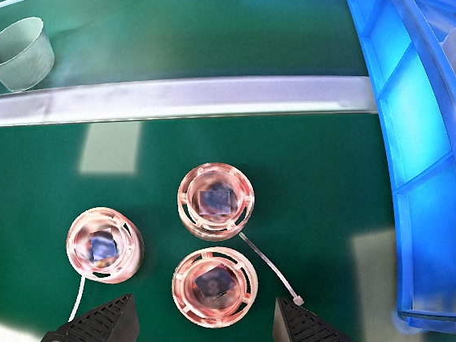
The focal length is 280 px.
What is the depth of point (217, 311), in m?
0.166
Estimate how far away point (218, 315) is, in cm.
15.5
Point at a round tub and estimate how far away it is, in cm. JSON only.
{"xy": [10, 51], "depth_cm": 30.8}
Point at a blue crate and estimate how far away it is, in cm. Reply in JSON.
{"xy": [422, 124], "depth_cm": 19.7}
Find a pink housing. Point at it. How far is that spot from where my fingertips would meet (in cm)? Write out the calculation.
Where the fingertips would meet: at (205, 308), depth ≈ 13.4 cm
Pink housing: at (221, 204), depth ≈ 20.5 cm
Ahead = object depth - fingertip depth = 20.5 - 13.4 = 7.1 cm
Right of the fingertips ≈ 0.9 cm
Down from the fingertips ≈ -4.3 cm
Straight-line distance = √(ahead² + right² + down²) = √(7.1² + 0.9² + (-4.3)²) = 8.3 cm
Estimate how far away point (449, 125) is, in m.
0.145
